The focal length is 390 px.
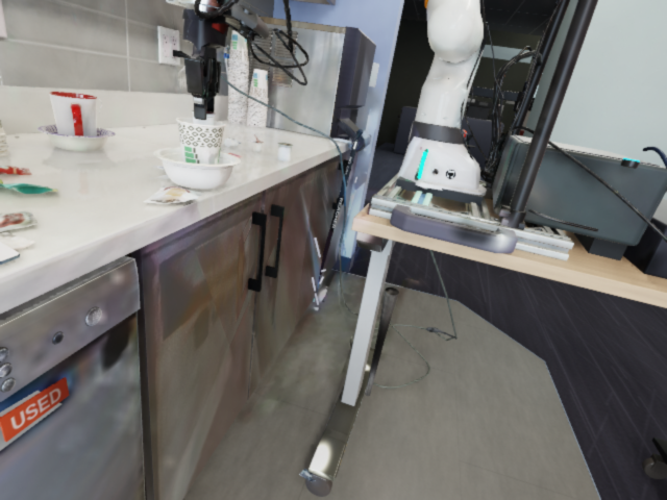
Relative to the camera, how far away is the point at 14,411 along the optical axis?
418mm

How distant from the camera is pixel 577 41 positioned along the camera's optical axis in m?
0.627

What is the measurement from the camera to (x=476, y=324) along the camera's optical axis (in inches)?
84.26

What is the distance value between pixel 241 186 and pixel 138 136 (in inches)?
20.47

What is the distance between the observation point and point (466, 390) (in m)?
1.625

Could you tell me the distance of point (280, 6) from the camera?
2.045 metres

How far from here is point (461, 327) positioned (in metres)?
2.084

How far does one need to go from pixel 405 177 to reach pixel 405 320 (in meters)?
1.257

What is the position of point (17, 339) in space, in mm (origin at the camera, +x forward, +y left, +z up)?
(398, 326, -92)

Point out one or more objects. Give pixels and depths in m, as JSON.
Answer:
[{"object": "wrapped sweet", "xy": [27, 221], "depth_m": 0.484}, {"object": "white bowl", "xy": [173, 163], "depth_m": 0.691}]

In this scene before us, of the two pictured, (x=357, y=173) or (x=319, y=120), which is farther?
(x=357, y=173)

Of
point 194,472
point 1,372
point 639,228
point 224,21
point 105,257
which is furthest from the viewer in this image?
point 194,472

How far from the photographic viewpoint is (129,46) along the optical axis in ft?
3.961

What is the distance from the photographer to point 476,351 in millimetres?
1898

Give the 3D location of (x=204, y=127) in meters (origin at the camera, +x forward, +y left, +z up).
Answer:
(0.697, 0.232, 0.221)

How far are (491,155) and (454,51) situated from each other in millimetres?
230

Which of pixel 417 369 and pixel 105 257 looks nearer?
pixel 105 257

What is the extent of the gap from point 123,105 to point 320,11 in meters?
1.259
